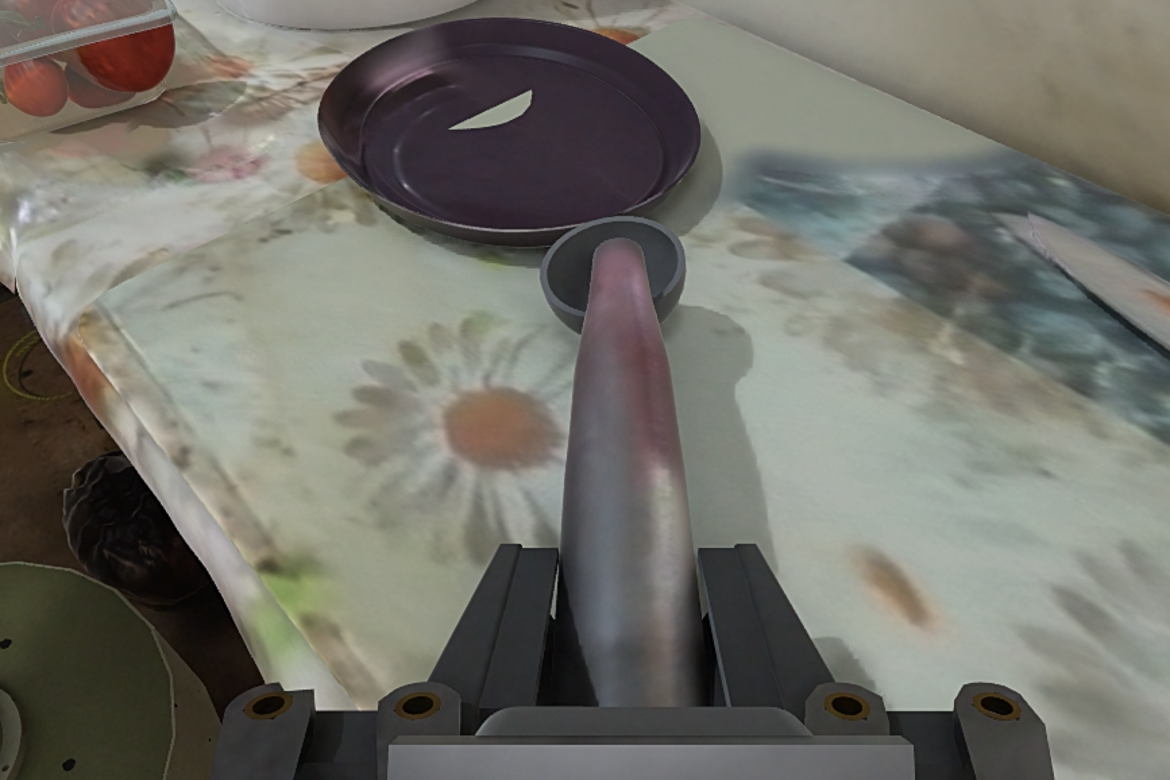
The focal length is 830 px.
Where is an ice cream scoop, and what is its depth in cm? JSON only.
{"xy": [614, 620], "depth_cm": 14.8}
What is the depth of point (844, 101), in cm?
36.4
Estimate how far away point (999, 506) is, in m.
0.220
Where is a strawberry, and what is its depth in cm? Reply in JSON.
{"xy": [139, 54], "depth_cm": 34.0}
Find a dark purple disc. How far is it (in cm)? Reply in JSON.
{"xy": [610, 108], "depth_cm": 35.9}
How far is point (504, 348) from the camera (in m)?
0.260
